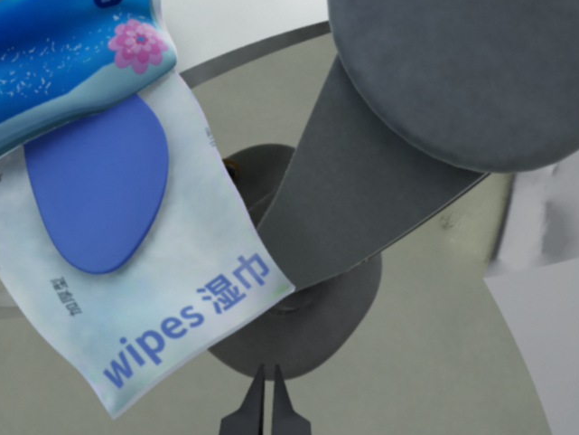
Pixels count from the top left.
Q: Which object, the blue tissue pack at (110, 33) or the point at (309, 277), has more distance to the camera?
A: The point at (309, 277), I'd say.
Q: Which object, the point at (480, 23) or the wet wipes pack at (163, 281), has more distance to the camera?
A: The wet wipes pack at (163, 281), I'd say.
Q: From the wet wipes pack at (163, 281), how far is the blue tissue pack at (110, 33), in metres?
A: ~0.125 metres
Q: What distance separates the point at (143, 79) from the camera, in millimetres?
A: 124 millimetres or so.
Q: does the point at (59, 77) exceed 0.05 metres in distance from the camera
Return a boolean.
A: True
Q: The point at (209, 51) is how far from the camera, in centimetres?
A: I'd estimate 17.3 centimetres.
